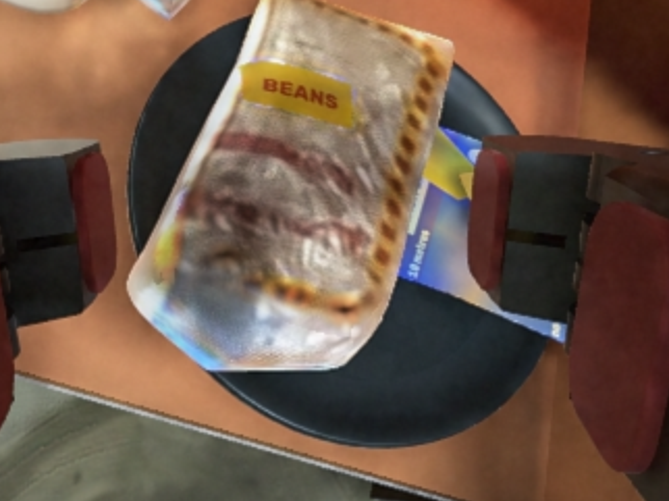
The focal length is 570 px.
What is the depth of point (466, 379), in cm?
31.9
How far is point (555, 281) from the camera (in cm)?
12.8
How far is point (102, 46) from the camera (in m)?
0.316
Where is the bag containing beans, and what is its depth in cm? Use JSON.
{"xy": [323, 129], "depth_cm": 25.6}
